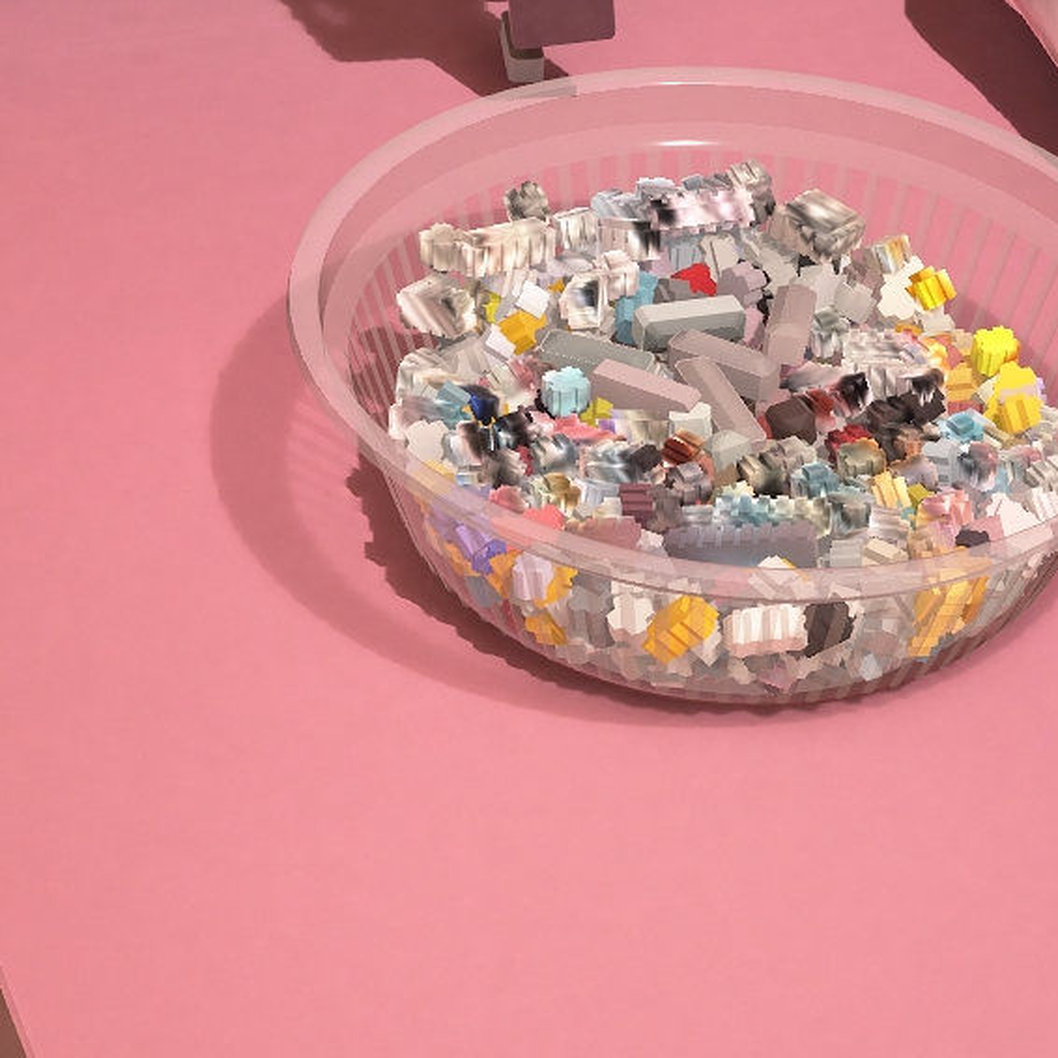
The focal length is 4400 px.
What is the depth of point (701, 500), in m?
0.756
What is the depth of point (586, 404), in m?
0.777
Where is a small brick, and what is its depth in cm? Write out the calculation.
Pixel: (746, 369)
Opposite edges: (667, 345), (779, 383)
Size in pixels = √((779 − 667)² + (383 − 345)²) = 118 px
Actual size ≈ 2.1 cm
Depth = focal length × actual size / size in pixels = 4400 × 2.1 / 118 = 78.3 cm
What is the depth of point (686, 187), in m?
0.818
